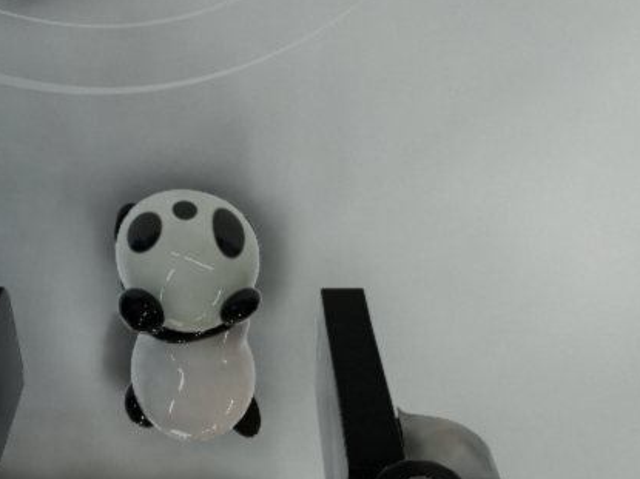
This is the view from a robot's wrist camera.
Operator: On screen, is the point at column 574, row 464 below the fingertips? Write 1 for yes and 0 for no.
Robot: 1
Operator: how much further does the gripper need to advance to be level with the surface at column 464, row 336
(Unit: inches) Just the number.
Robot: 0.5
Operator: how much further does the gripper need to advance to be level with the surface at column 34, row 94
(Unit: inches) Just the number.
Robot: 0.5
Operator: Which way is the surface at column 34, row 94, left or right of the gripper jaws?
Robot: left
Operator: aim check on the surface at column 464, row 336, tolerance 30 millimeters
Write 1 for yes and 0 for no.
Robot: 0
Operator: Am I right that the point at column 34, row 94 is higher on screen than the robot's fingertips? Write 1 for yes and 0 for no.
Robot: 1
